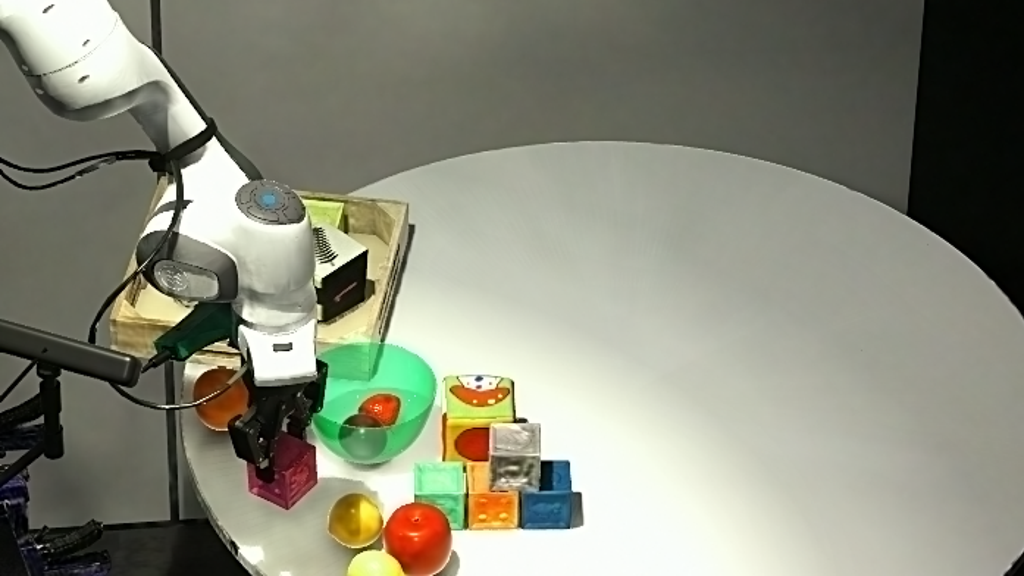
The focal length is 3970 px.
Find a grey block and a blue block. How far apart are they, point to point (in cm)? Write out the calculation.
Grey block: at (512, 454), depth ≈ 426.9 cm
Blue block: at (536, 516), depth ≈ 432.6 cm
Offset across the image ≈ 7.6 cm
Depth offset = 432.6 − 426.9 = 5.7 cm
Distance = √(offset across the image² + depth offset²) = √(7.6² + 5.7²) = 9.5 cm
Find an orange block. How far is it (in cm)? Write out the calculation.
Pixel: (484, 503)
Edge pixels: (466, 495), (518, 495)
Apparent span = 518 − 466 = 52 px
Real span ≈ 5.7 cm
Distance from the camera = focal length × real span / apparent span = 3970 × 5.7 / 52 = 435.2 cm
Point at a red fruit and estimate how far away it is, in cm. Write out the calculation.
Pixel: (409, 535)
Edge pixels: (383, 539), (452, 539)
Apparent span = 452 − 383 = 69 px
Real span ≈ 7.3 cm
Distance from the camera = focal length × real span / apparent span = 3970 × 7.3 / 69 = 420.0 cm
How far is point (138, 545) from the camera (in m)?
5.406
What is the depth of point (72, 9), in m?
3.882
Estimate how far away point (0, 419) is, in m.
4.460
